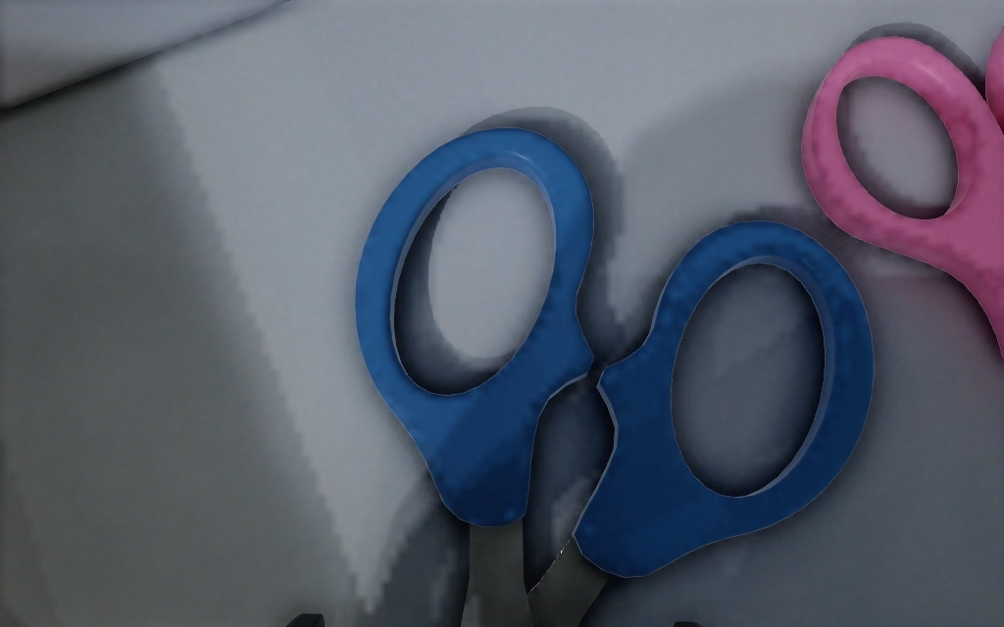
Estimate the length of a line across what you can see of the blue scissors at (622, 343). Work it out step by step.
Physical span ≈ 6.6 cm
Edges: (402, 424), (840, 264)
Span in the image = √((840 − 402)² + (424 − 264)²) = 466 px
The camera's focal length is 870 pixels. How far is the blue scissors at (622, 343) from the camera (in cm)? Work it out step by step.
Depth = focal length × physical span / span in the image = 870 × 6.6 / 466 = 12.3 cm
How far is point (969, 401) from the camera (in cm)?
12.7
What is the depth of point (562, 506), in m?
0.124
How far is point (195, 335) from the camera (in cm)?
13.0
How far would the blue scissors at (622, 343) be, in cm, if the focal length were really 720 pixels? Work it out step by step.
Depth = focal length × physical span / span in the image = 720 × 6.6 / 466 = 10.2 cm
